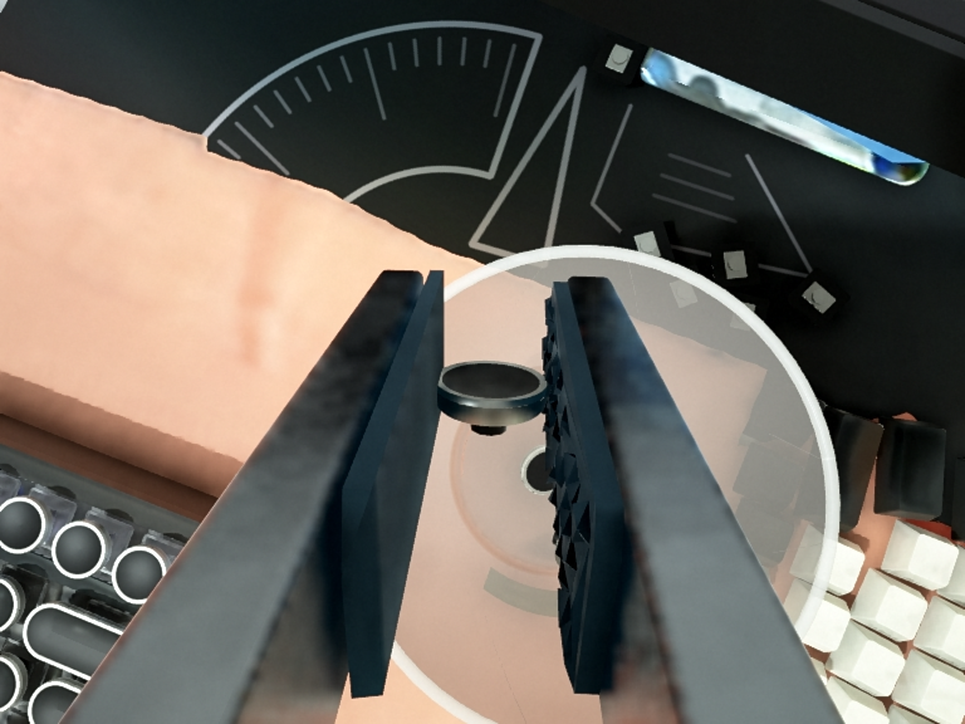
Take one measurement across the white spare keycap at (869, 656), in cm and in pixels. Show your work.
Real size ≈ 1.7 cm
Edge pixels: (854, 685), (880, 637)
Apparent size = √((880 − 854)² + (685 − 637)²) = 55 px
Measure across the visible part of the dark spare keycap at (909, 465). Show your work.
Real size ≈ 3.2 cm
Edge pixels: (906, 518), (913, 420)
Apparent size = √((913 − 906)² + (518 − 420)²) = 98 px
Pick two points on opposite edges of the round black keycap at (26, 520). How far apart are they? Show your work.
Real size ≈ 1.6 cm
Edge pixels: (26, 495), (26, 552)
Apparent size = 552 − 495 = 57 px
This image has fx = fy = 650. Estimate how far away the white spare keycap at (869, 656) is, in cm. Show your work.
Depth = focal length × real size ÷ apparent size = 650 × 1.7 ÷ 55 = 20.1 cm
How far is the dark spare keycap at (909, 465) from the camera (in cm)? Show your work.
Depth = focal length × real size ÷ apparent size = 650 × 3.2 ÷ 98 = 21.2 cm
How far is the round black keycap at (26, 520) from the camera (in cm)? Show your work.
Depth = focal length × real size ÷ apparent size = 650 × 1.6 ÷ 57 = 18.2 cm
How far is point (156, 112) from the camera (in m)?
0.243
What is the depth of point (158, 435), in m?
0.227
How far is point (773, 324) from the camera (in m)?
0.223
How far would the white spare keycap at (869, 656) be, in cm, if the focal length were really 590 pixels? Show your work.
Depth = focal length × real size ÷ apparent size = 590 × 1.7 ÷ 55 = 18.2 cm
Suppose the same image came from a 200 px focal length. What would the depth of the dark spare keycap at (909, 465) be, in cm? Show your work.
Depth = focal length × real size ÷ apparent size = 200 × 3.2 ÷ 98 = 6.5 cm
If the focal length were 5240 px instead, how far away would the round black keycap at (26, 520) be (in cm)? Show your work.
Depth = focal length × real size ÷ apparent size = 5240 × 1.6 ÷ 57 = 147.1 cm
